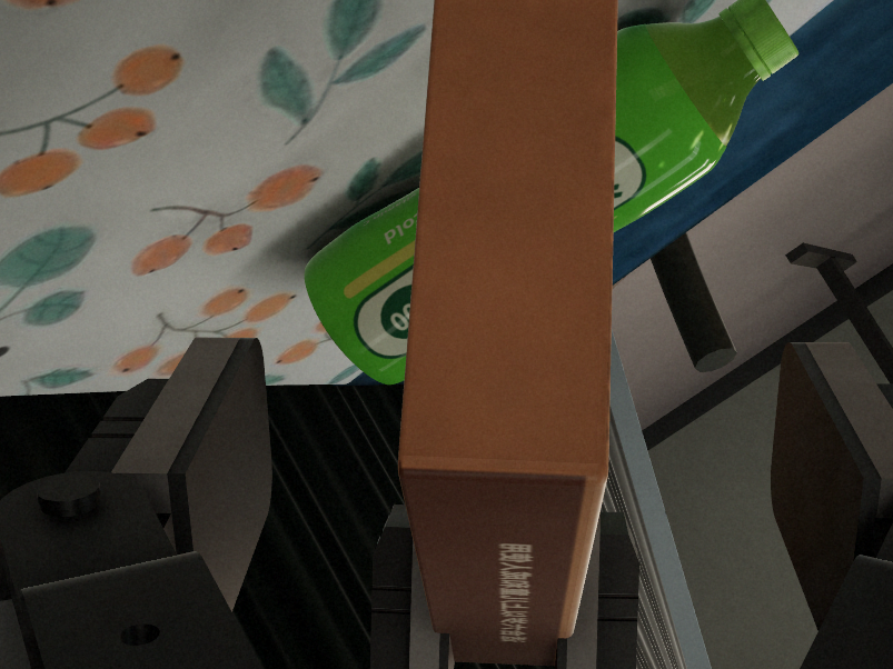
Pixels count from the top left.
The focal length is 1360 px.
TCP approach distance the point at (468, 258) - 1.2 cm
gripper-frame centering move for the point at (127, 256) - left: 13.9 cm, down: 8.2 cm
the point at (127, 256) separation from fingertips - 36.1 cm
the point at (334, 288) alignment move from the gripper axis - left: 7.3 cm, down: 11.1 cm
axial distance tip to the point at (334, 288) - 36.9 cm
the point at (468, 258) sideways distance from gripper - left: 0.6 cm
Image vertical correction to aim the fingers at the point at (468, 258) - up
